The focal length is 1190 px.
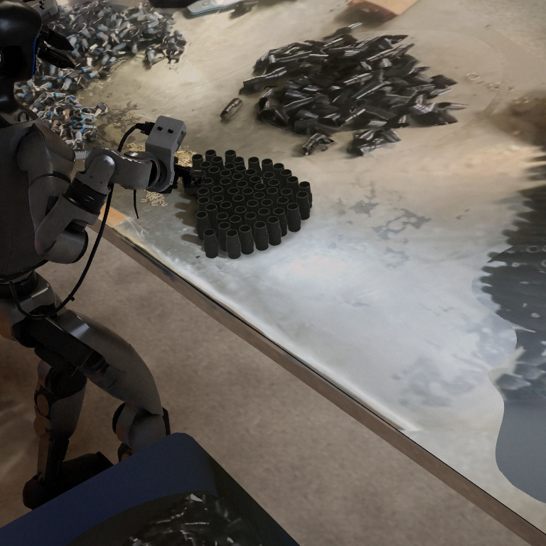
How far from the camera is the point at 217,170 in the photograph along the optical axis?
2234mm

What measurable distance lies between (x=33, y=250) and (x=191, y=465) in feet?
1.950

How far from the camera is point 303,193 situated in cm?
215.1

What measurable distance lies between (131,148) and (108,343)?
0.400 metres

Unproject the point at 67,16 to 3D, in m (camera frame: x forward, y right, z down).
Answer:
(2.811, -0.483, -0.603)

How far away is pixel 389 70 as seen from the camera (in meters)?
2.512

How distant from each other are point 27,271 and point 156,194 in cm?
43.3

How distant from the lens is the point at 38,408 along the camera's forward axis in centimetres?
266.6

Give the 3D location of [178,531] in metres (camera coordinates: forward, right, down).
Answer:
(2.272, -0.179, 0.492)

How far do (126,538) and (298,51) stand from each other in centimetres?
109.4

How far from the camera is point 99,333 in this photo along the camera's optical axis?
2241mm

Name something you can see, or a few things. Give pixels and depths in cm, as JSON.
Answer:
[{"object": "dark grey fitting", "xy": [209, 234], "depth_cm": 209.0}]

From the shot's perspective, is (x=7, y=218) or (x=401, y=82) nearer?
(x=7, y=218)

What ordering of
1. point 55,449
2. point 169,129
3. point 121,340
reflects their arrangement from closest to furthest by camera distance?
point 169,129 → point 121,340 → point 55,449

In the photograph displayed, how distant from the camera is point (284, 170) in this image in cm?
220.7

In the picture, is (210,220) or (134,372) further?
(134,372)

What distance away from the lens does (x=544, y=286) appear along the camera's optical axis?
1926 mm

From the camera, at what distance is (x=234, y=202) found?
214.5 cm
